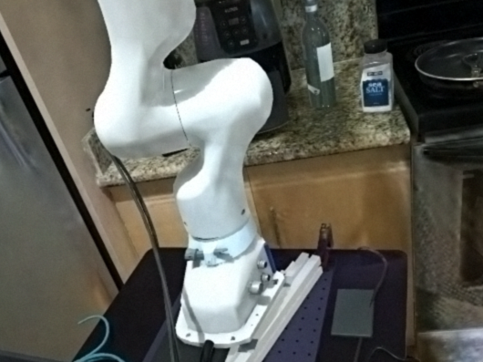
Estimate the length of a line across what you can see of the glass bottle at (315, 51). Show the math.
Real span ≈ 7.4 cm
Edges: (302, 53), (330, 49)
Span in the image = √((330 - 302)² + (53 - 49)²) = 28 px
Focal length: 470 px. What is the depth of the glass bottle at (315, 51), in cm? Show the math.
Depth = focal length · real span / span in the image = 470 · 7.4 / 28 = 124.2 cm
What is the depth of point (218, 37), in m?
1.275
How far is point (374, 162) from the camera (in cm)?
118.5
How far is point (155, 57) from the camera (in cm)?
56.1
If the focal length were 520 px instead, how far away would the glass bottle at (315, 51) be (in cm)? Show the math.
Depth = focal length · real span / span in the image = 520 · 7.4 / 28 = 137.4 cm
